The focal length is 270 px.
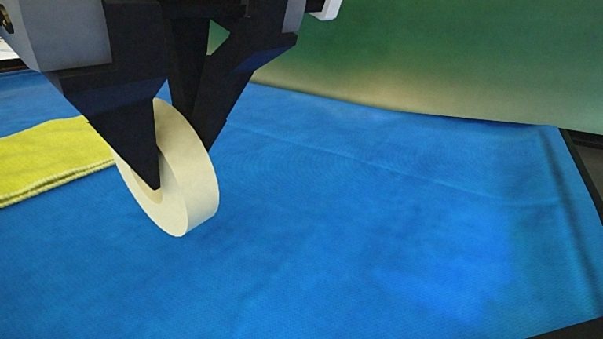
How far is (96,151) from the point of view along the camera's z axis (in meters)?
0.284

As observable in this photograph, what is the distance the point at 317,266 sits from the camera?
173 mm

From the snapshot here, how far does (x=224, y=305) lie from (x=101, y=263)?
8.9 cm

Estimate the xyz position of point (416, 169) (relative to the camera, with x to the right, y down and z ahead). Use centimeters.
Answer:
(11.6, 0.0, 27.5)

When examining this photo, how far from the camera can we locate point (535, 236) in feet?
0.610

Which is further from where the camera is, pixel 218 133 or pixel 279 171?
pixel 279 171

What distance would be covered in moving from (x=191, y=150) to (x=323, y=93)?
38.0 cm

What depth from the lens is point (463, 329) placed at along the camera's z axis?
0.140 meters

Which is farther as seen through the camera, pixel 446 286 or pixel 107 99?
pixel 446 286

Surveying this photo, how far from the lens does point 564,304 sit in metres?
0.140

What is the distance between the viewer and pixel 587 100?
305 millimetres

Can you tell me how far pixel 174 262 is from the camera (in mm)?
174

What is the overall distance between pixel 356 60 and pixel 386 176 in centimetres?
24.2

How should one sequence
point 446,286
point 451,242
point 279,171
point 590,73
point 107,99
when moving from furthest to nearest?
1. point 590,73
2. point 279,171
3. point 451,242
4. point 446,286
5. point 107,99

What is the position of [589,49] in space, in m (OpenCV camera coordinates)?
(0.311, -0.130, 0.294)

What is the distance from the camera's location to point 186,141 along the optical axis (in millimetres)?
121

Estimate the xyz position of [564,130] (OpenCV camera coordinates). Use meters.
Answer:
(0.302, -0.045, 0.313)

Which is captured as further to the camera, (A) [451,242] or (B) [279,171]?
(B) [279,171]

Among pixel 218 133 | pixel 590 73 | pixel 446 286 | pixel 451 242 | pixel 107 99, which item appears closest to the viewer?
pixel 107 99

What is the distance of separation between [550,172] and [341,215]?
190 millimetres

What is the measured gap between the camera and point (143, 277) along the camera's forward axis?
0.540ft

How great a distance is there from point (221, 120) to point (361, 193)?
14.9 centimetres

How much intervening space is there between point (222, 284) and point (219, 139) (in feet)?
0.668
